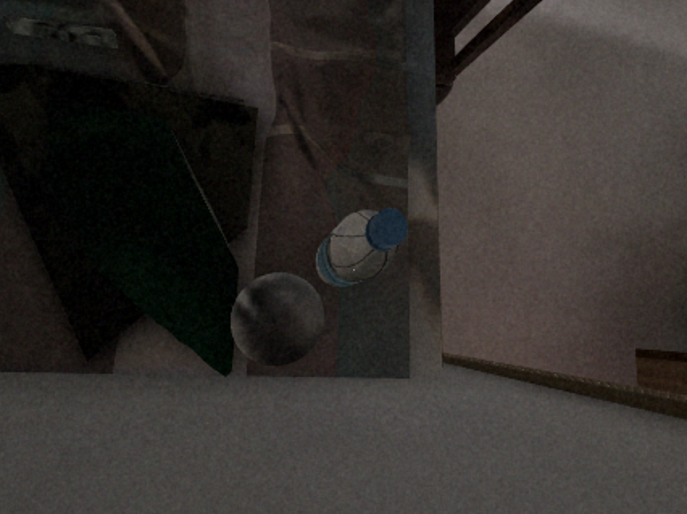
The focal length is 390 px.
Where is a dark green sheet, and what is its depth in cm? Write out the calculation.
Pixel: (99, 181)
Opposite edges: (81, 105), (224, 377)
Size in the image = sqrt((224 - 81)**2 + (377 - 105)**2) = 307 px
Real size ~ 34.6 cm
Depth = focal length * real size / size in the image = 390 * 34.6 / 307 = 44.0 cm
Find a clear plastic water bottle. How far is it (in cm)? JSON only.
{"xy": [371, 255], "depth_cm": 34.5}
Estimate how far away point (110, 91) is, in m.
0.469
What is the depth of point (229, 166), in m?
0.492
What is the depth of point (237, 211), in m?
0.484
